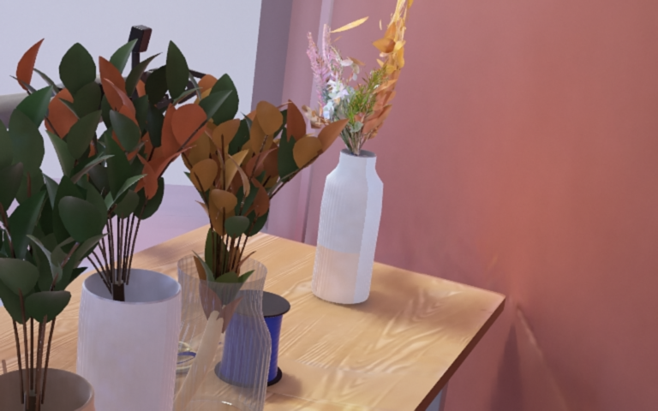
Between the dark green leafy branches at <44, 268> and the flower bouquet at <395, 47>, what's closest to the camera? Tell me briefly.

That would be the dark green leafy branches.

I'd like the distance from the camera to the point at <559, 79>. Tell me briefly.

That's 4.9 ft.

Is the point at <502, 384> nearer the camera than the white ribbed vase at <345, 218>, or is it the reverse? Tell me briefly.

The white ribbed vase at <345, 218>, I think.

